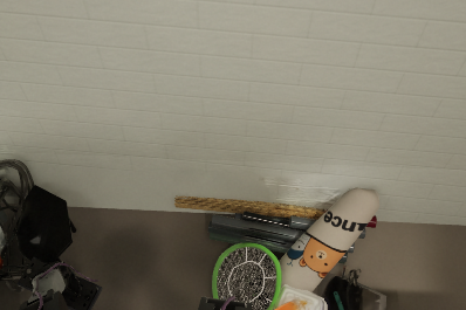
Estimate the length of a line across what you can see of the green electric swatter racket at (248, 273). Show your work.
True span ≈ 15.4 cm
Edges: (243, 294), (257, 243)
Span in the image = √((257 - 243)² + (294 - 243)²) = 53 px
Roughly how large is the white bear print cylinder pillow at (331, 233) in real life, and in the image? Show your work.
True span ≈ 36.2 cm
Edges: (288, 285), (370, 189)
Span in the image = √((370 - 288)² + (285 - 189)²) = 126 px
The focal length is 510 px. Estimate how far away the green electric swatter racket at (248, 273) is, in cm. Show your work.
Depth = focal length × true span / span in the image = 510 × 15.4 / 53 = 148.2 cm
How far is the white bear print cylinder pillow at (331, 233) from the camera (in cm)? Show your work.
Depth = focal length × true span / span in the image = 510 × 36.2 / 126 = 146.5 cm
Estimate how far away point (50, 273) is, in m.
1.16
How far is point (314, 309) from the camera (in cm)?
140.9
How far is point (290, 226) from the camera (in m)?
1.57
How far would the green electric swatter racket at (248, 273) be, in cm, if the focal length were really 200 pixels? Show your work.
Depth = focal length × true span / span in the image = 200 × 15.4 / 53 = 58.1 cm
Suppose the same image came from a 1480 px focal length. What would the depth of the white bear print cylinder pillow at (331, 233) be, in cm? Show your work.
Depth = focal length × true span / span in the image = 1480 × 36.2 / 126 = 425.2 cm
